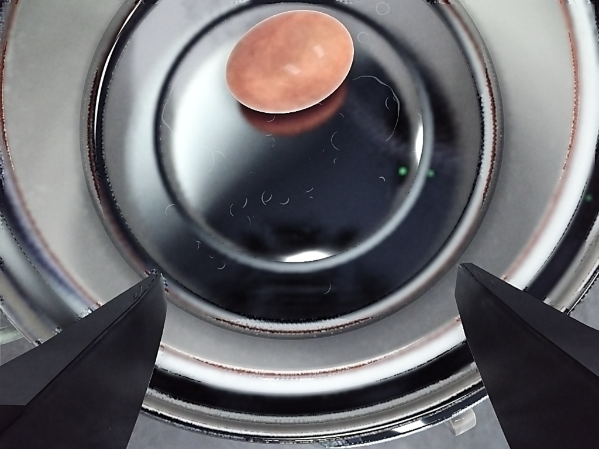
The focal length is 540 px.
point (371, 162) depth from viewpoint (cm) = 25.8
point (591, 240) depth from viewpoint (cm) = 17.6
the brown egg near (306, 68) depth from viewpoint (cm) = 22.3
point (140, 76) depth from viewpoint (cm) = 26.3
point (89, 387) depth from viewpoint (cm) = 9.6
